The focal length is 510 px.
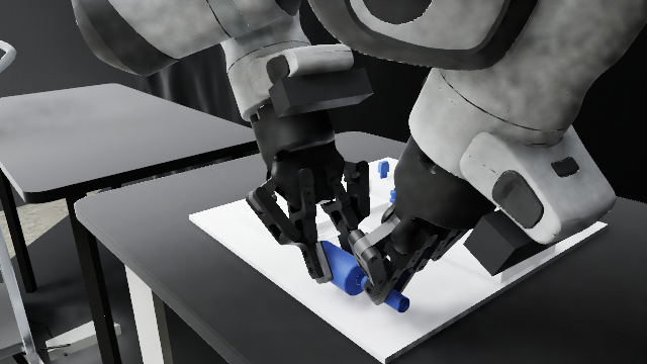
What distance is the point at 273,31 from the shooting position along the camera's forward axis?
460mm

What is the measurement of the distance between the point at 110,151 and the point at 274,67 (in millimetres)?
787

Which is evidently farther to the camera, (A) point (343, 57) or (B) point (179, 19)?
(A) point (343, 57)

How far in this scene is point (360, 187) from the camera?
0.506 metres

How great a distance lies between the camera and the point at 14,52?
1.297 meters

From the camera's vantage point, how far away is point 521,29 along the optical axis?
239 millimetres

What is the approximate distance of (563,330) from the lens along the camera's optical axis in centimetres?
44.6

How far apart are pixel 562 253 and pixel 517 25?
408 millimetres

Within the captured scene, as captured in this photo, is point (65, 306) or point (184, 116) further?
point (65, 306)

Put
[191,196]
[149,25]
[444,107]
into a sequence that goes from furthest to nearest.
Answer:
[191,196]
[149,25]
[444,107]

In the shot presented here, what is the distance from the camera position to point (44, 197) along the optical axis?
88.3 cm

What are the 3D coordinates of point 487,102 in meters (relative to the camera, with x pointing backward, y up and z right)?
(-0.271, 0.043, 0.088)

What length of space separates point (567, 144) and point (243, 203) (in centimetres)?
50.7

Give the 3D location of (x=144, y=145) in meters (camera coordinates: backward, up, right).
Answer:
(-1.141, 0.083, -0.405)

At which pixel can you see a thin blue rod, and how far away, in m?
[400,301], 0.423 m

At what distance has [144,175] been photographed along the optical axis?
39.03 inches

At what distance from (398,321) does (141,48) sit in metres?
0.319

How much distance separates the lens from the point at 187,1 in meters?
0.384
